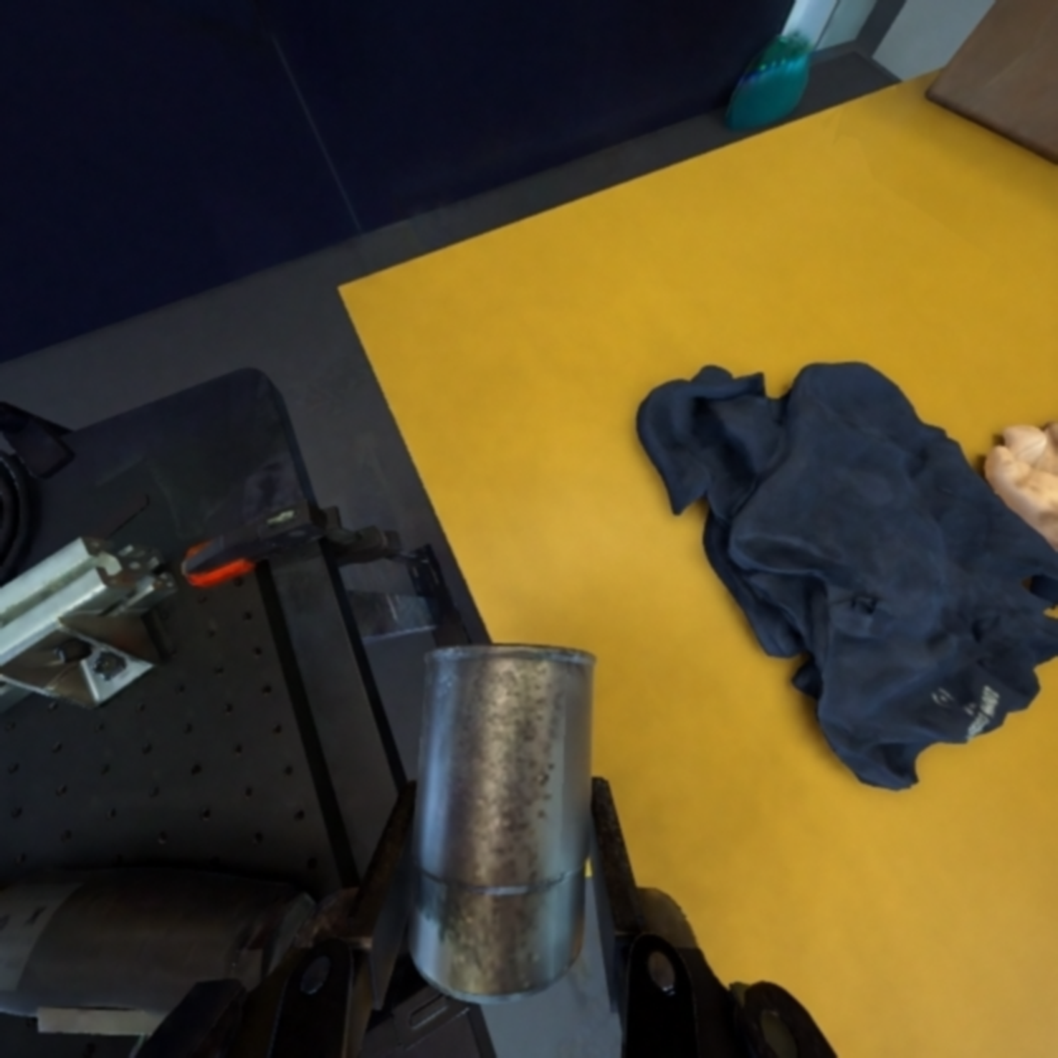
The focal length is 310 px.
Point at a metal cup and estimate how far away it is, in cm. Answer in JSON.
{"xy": [506, 867], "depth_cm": 7.3}
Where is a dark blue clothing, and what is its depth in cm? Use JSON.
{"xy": [896, 624], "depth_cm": 19.9}
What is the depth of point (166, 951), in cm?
14.2
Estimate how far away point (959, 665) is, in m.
0.20
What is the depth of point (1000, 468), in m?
0.23
